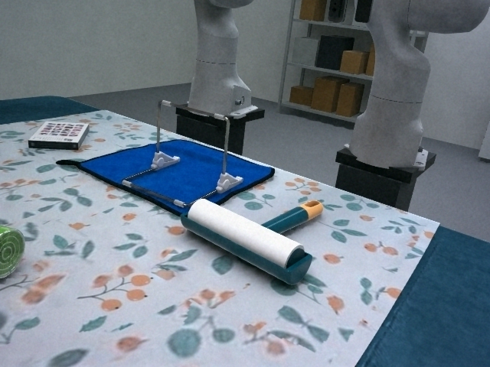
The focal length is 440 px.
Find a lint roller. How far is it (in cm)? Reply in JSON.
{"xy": [276, 248], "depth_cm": 52.4}
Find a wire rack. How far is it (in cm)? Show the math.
Position in the image: (223, 181)
Edges: (173, 202), (208, 112)
Span in pixels = √((208 − 173)² + (202 − 112)²) = 97 px
Actual span ≈ 16.0 cm
Depth = focal length × actual span / span in pixels = 440 × 16.0 / 97 = 72.6 cm
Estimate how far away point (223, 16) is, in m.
1.170
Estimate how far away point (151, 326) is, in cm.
44.2
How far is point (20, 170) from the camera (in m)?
0.764
